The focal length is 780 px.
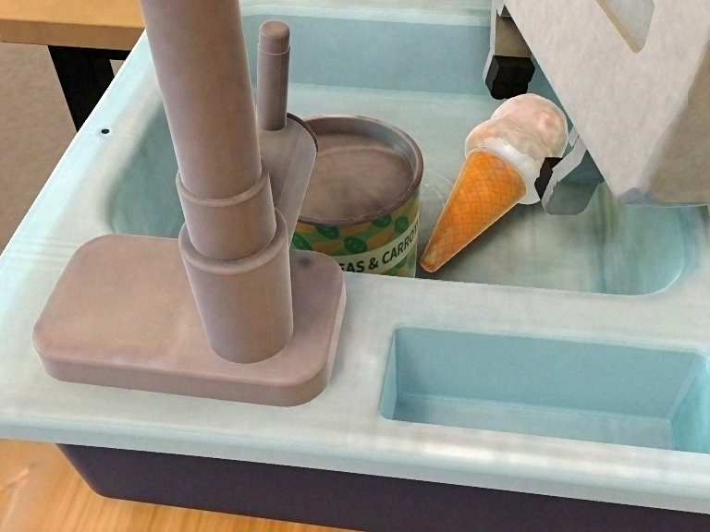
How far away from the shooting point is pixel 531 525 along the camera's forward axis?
253mm

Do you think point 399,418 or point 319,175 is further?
point 319,175

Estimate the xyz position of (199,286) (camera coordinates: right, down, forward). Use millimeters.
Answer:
(-39, 5, 197)

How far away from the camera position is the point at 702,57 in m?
0.206

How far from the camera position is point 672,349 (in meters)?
0.234

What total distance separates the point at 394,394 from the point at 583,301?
0.222 ft

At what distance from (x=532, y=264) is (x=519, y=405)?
8.7cm

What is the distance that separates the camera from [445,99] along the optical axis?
1.347 feet

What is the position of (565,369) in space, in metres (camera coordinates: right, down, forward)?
(0.066, 0.033, 0.247)

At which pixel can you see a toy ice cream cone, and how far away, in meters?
[504, 177], 0.327 meters

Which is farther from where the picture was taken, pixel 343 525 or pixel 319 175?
pixel 319 175

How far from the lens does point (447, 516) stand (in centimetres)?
25.7

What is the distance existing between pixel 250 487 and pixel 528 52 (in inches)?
9.00

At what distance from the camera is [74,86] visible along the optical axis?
2.248ft

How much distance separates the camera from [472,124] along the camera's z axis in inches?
15.81

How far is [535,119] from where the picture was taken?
332mm

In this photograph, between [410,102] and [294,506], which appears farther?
[410,102]
